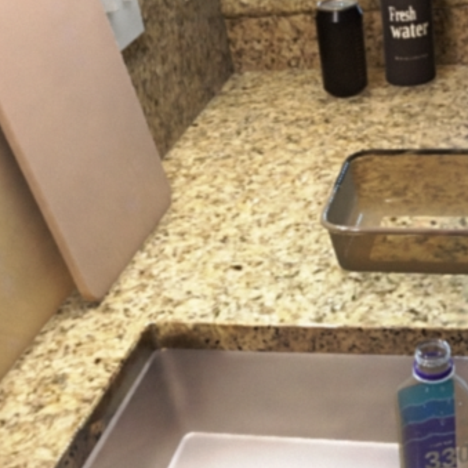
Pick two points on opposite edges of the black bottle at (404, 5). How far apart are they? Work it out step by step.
Physical size ≈ 6.8 cm
Endpoints: (381, 8), (431, 3)
Size in pixels = √((431 - 381)² + (8 - 3)²) = 50 px
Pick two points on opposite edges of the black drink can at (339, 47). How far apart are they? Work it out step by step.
Physical size ≈ 6.4 cm
Endpoints: (319, 49), (365, 45)
Size in pixels = √((365 - 319)² + (49 - 45)²) = 46 px
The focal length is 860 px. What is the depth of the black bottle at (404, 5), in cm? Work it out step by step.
Distance from the camera = focal length × physical size / size in pixels = 860 × 6.8 / 50 = 117.0 cm
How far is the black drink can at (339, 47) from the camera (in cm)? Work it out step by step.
Distance from the camera = focal length × physical size / size in pixels = 860 × 6.4 / 46 = 119.7 cm
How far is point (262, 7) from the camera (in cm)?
126.8
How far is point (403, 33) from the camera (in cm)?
116.6
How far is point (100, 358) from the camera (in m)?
0.765
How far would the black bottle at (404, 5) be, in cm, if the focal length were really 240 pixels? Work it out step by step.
Distance from the camera = focal length × physical size / size in pixels = 240 × 6.8 / 50 = 32.6 cm
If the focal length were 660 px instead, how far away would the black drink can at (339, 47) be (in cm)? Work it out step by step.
Distance from the camera = focal length × physical size / size in pixels = 660 × 6.4 / 46 = 91.8 cm
